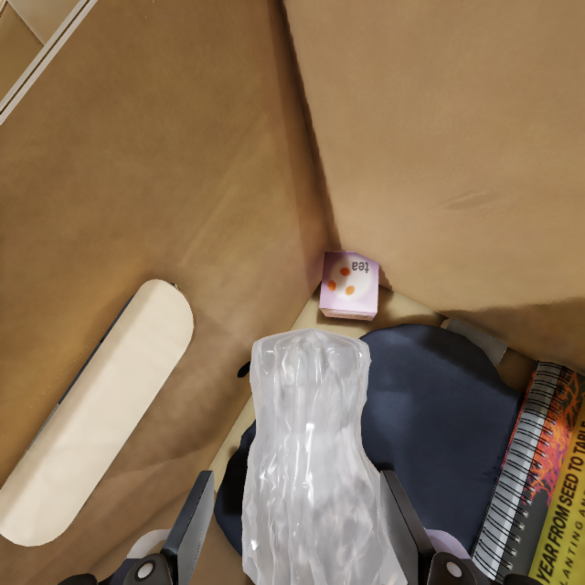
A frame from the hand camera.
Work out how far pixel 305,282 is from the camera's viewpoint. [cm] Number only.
24

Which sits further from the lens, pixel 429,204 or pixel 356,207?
pixel 356,207

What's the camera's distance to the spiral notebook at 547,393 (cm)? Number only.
18

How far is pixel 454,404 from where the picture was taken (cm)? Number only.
19

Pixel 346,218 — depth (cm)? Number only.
18

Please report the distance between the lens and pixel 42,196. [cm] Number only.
5

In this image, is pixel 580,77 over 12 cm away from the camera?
no

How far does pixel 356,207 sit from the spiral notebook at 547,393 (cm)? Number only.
21

